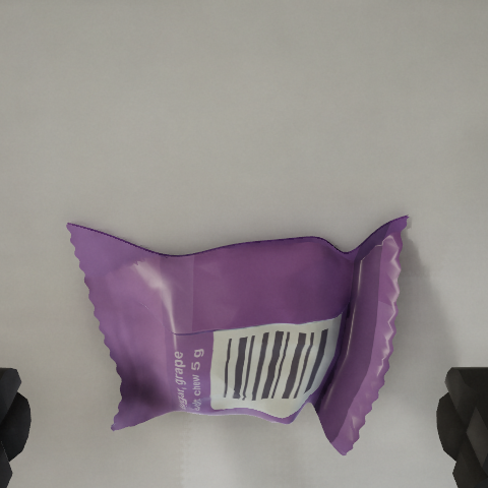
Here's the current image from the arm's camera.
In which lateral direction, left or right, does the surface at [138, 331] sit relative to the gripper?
left
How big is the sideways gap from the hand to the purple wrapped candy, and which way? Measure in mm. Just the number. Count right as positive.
5
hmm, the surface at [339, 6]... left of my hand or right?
right
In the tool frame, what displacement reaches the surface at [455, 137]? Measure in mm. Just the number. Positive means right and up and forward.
39, 42, 18
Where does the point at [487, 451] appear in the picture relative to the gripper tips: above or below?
below
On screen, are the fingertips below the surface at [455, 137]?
yes
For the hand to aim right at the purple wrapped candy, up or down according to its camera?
up
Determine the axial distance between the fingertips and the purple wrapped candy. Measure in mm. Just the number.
10
